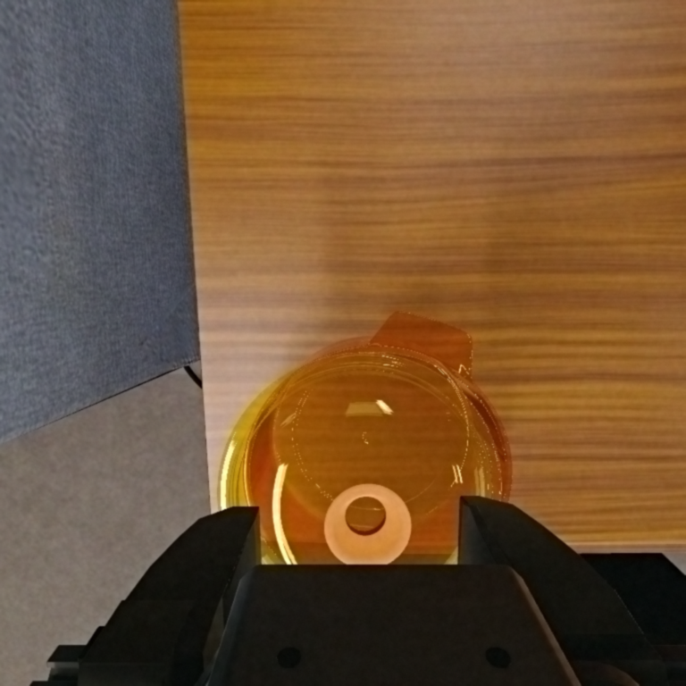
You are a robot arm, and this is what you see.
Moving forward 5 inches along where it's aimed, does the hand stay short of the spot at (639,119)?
No.
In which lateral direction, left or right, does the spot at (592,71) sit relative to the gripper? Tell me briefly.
Right for the spot at (592,71).
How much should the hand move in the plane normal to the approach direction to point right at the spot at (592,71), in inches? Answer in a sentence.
It's 3.3 inches to the right and 5.1 inches up.
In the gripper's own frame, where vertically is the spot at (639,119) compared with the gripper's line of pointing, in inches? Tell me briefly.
A correction of 4.5 inches up.
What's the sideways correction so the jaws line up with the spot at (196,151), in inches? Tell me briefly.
Close to 2.2 inches to the left.
